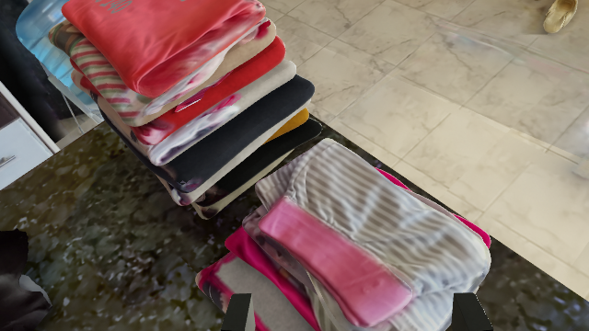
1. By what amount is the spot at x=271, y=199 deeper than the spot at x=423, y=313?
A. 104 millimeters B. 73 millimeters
A
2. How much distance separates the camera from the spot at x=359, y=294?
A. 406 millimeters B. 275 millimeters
A
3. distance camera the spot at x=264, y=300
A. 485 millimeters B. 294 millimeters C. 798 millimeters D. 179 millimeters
A
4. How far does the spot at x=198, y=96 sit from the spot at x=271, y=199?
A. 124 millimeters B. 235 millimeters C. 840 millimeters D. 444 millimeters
A
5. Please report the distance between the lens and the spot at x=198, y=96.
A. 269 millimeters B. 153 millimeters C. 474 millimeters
C
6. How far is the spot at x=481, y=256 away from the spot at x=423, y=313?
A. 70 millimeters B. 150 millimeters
A
